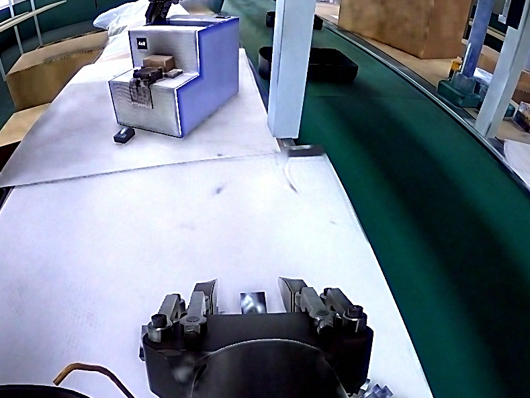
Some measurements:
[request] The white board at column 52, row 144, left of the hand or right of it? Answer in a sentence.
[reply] Relative to the gripper, the white board at column 52, row 144 is on the left.
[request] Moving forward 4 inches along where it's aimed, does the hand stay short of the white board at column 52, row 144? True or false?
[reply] True
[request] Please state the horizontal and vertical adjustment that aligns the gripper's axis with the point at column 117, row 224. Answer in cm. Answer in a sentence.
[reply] To center the point at column 117, row 224 on the tool axis, the gripper moves 13.1 centimetres to the left and 3.4 centimetres up.
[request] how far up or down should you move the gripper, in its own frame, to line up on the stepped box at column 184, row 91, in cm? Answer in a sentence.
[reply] The TCP, moving up or down in the gripper's own frame to center on the stepped box at column 184, row 91, needs to go 19.5 centimetres up.
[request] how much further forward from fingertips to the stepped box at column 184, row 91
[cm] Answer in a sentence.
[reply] The gripper's remaining advance to be level with the stepped box at column 184, row 91 is 17.1 centimetres.
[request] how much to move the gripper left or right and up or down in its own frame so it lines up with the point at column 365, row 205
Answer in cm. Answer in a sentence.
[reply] The in-plane displacement from the gripper axis to the point at column 365, row 205 amounts to 14.3 centimetres to the right and 5.0 centimetres up.
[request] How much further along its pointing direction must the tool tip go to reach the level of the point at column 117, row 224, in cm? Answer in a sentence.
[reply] Moving straight along its axis, the tool tip reaches the level of the point at column 117, row 224 after 8.6 centimetres.
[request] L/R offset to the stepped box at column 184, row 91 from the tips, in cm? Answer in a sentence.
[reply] Measured left/right from the fingertips, the stepped box at column 184, row 91 sits 7.4 centimetres to the left.
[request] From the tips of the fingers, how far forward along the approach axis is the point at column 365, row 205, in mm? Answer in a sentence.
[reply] Projected onto the approach axis, the distance from the fingertips to the point at column 365, row 205 comes to 121 millimetres.
